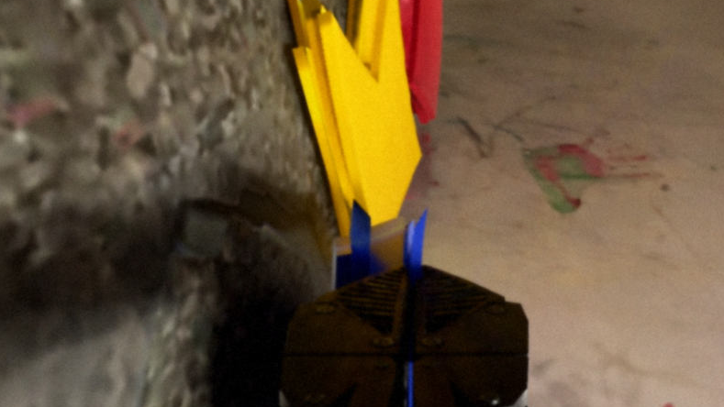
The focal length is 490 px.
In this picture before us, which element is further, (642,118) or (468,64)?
(468,64)

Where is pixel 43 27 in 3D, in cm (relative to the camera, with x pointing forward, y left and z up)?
(13.1, 7.6, 4.3)

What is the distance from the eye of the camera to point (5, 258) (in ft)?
0.414

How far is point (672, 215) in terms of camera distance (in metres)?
0.456

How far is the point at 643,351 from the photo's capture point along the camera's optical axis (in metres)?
0.350

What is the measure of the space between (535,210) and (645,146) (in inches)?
7.43

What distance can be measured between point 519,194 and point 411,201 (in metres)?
0.118

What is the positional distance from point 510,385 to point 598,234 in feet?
1.370

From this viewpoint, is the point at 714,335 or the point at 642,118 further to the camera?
the point at 642,118

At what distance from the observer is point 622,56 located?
2.449ft

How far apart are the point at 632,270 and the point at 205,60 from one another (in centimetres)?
38.8

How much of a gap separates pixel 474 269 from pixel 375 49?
0.217 metres

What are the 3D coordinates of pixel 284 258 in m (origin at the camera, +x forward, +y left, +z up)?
(0.272, 0.040, -0.029)

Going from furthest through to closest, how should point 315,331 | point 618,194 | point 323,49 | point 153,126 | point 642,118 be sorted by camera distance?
point 642,118
point 618,194
point 323,49
point 153,126
point 315,331

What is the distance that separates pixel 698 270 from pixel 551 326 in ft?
0.497

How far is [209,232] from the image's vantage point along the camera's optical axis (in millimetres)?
204

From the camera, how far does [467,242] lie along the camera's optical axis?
46.8cm

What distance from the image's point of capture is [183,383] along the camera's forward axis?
19.4 cm

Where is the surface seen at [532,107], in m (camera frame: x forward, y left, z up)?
(0.653, -0.239, 0.133)

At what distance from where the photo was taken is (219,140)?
20.6 centimetres

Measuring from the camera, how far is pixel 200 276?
7.87 inches

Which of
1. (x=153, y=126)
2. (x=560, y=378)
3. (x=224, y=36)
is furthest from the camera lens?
(x=560, y=378)
